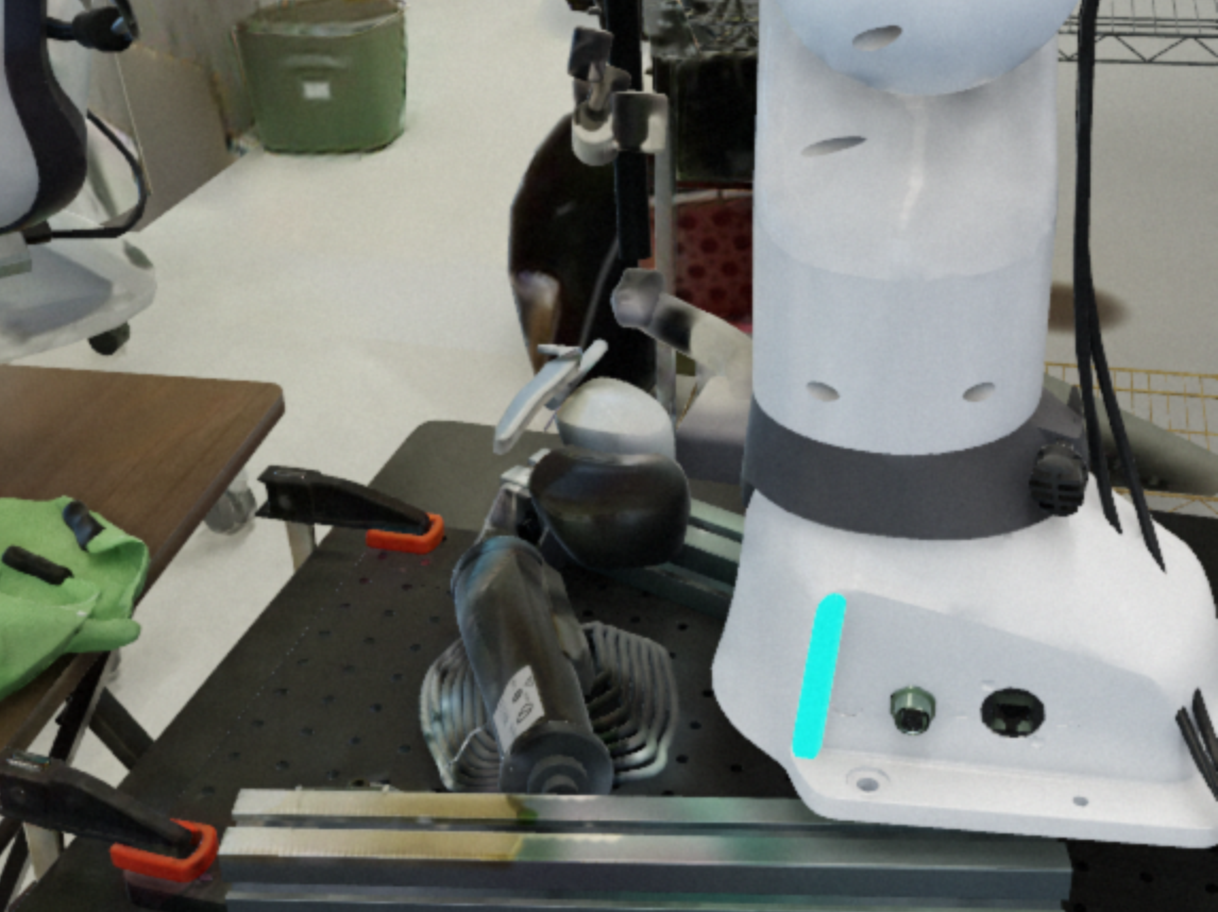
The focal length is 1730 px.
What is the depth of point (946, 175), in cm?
60.2
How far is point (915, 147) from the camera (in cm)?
61.0
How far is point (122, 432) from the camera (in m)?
1.130
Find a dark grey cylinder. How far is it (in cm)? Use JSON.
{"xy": [513, 694], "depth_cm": 75.7}
